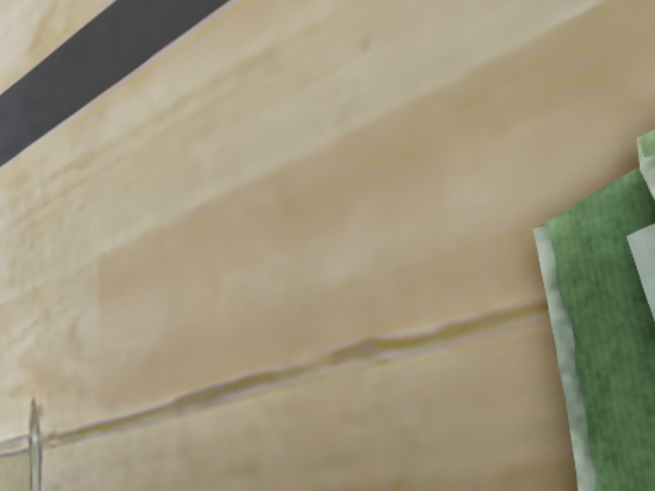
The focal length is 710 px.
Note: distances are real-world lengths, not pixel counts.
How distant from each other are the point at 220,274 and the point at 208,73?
74 millimetres

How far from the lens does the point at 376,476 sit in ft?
0.59

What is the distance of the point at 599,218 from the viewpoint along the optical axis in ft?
0.49

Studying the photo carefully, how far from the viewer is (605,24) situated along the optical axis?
16.1 centimetres

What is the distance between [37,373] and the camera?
0.966 feet

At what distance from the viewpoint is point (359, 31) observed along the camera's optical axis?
209 millimetres

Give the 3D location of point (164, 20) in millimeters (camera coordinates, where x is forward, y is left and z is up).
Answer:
(276, 63, 87)

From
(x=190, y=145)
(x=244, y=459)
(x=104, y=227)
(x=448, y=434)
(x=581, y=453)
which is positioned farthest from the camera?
(x=104, y=227)

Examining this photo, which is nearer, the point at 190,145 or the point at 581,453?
the point at 581,453

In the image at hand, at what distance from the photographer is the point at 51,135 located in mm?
319

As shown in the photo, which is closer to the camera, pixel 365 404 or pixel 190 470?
pixel 365 404

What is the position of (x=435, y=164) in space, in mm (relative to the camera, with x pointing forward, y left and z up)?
(184, -28, 21)

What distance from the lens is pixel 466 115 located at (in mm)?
181

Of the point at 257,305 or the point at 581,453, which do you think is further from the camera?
the point at 257,305

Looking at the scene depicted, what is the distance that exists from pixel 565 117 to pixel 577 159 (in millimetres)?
11

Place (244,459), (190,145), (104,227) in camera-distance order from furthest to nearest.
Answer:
(104,227) → (190,145) → (244,459)

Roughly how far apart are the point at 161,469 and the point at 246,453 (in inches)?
1.58

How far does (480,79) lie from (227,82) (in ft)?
0.32

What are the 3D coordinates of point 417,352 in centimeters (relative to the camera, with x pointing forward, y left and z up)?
(17.9, -2.3, -2.7)

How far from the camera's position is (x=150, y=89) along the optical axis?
0.27 m

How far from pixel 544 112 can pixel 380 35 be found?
0.06 m

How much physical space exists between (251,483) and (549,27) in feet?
0.49

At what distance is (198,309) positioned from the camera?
0.774ft
